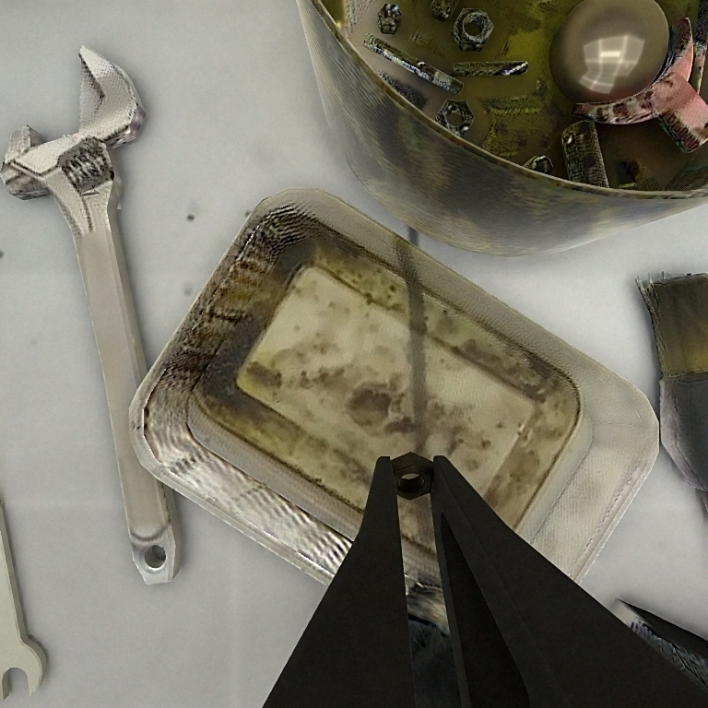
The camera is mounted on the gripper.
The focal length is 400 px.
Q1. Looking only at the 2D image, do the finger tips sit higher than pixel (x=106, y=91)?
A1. No.

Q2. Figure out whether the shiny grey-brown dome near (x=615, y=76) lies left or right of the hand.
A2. Right, no doubt.

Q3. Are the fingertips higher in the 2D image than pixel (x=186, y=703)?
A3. Yes.

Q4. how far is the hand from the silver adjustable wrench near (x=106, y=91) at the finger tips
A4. It measures 18.9 centimetres.

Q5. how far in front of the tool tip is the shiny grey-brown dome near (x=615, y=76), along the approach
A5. Around 9.6 centimetres to go.

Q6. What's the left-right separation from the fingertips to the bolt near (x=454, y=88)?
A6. 2.3 centimetres to the right or so.

